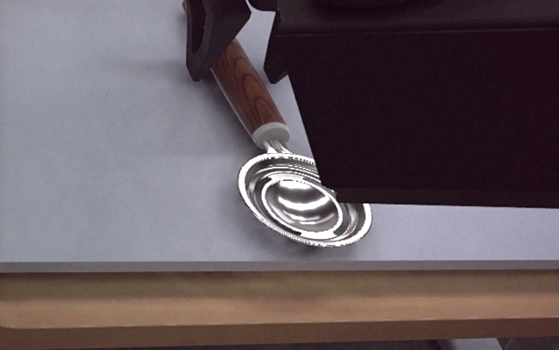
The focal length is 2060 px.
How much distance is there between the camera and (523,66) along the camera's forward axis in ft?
2.211

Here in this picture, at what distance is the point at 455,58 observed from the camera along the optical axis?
685mm

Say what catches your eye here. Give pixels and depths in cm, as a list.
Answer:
- kitchen utensil (308, 199): 107.7 cm

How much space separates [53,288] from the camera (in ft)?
3.277

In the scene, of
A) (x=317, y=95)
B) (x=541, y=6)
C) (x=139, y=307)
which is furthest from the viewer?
(x=139, y=307)

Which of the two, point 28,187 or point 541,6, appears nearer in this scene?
point 541,6

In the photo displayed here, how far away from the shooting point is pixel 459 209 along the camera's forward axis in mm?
1122

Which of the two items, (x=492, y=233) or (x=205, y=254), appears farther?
(x=492, y=233)

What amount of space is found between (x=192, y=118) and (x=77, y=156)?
0.268 ft

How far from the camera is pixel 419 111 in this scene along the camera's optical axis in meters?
0.705

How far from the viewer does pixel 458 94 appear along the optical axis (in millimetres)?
693

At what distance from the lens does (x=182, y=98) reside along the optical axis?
111.3 cm

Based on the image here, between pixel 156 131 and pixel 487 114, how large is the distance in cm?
41.5

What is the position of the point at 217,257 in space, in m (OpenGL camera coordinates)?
(-0.031, -0.041, -1.025)

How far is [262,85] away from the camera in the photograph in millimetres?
1111

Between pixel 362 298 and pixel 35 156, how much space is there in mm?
185

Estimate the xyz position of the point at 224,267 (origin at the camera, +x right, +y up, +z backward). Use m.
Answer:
(-0.028, -0.046, -1.028)
